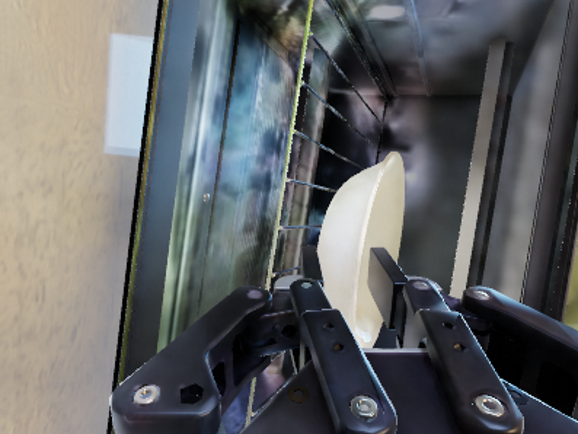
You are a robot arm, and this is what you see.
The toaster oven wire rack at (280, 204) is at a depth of 6.8in.
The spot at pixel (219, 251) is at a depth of 9.1in.
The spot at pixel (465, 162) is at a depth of 12.5in.
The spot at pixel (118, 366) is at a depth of 6.4in.
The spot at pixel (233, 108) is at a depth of 8.6in.
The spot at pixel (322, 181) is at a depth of 14.9in.
